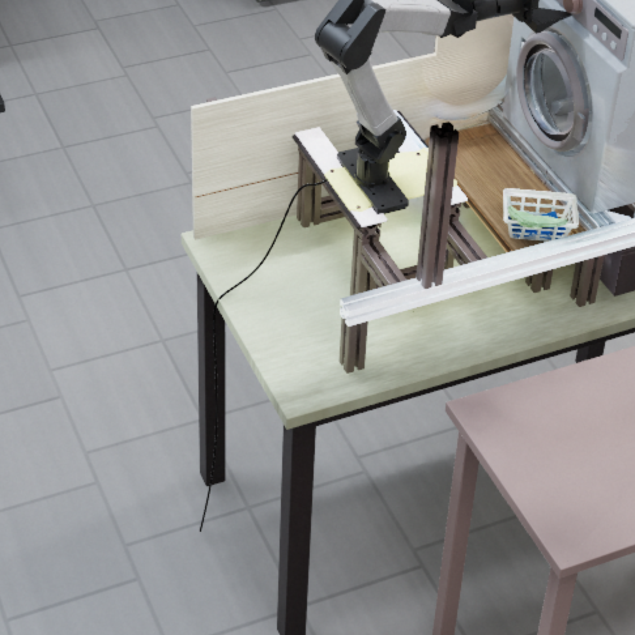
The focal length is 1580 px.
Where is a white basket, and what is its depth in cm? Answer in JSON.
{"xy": [511, 191], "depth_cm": 318.5}
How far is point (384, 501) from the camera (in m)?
3.739
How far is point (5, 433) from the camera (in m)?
3.883
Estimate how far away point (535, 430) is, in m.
2.924
